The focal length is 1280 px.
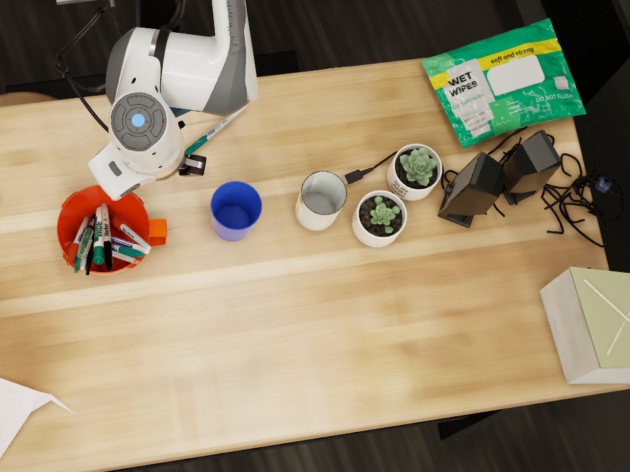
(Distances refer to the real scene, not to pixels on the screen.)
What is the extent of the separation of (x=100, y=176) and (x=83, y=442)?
42.3 cm

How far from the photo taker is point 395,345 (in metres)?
1.985

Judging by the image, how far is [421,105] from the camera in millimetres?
2100

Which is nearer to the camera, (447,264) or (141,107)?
(141,107)

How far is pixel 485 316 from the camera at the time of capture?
201.7 centimetres

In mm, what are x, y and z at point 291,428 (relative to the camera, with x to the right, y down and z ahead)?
(-35, 289, 1929)

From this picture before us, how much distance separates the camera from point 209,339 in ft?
6.393

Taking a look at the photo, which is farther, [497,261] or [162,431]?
[497,261]

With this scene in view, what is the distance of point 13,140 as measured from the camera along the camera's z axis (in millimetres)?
1992

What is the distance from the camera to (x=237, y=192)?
1958 millimetres

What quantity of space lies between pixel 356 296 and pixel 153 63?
1.870 feet

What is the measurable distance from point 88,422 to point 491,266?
2.205ft

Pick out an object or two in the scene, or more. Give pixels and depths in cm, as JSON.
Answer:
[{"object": "black cables", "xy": [600, 186], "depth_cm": 207.9}]

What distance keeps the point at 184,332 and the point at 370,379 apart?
29.3 cm

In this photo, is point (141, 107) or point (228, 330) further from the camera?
point (228, 330)

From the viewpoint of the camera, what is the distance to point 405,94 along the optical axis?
2.101 metres

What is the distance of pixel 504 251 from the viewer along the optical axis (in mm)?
2050

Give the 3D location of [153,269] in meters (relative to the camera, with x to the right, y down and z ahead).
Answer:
(-0.249, 0.051, 1.967)
